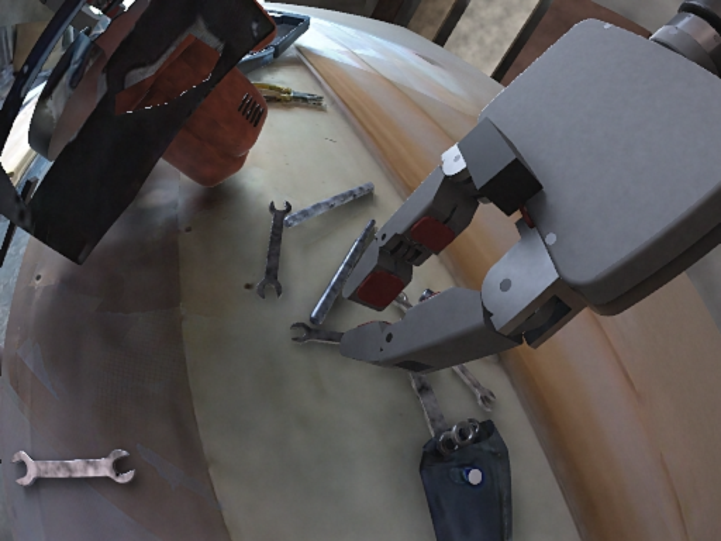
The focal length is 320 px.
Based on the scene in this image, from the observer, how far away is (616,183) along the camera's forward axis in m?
0.090

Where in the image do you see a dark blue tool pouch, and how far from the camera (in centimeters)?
[456,461], 19.7 centimeters

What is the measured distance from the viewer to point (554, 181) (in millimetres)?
117

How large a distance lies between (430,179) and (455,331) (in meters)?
0.112

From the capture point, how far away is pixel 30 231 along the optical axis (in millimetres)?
168

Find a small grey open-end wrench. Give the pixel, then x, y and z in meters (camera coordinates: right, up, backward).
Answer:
(313, 333), at (-0.039, -0.052, -0.258)

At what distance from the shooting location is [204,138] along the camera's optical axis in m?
0.263

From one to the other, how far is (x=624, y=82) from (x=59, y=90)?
0.324 metres

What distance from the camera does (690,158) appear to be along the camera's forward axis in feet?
0.204

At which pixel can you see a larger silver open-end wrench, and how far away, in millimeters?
(75, 467), 130 millimeters

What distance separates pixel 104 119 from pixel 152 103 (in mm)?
65

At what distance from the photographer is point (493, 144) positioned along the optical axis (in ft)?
0.410

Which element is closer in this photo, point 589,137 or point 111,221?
point 589,137

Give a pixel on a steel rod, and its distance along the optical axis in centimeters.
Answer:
[356, 192], 38.1 centimeters

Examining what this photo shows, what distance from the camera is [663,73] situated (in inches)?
2.84

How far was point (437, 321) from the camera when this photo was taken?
15.1 cm

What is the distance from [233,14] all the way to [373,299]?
0.765 ft

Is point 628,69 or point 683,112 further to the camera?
point 628,69

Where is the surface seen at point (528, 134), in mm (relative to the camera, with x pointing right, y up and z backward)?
(86, 70, -138)

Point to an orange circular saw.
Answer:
[111,82]

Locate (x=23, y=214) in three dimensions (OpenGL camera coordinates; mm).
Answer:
(-283, 47, -157)

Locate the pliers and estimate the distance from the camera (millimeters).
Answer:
(286,96), 510 millimeters

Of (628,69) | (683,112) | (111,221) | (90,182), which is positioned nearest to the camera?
(683,112)
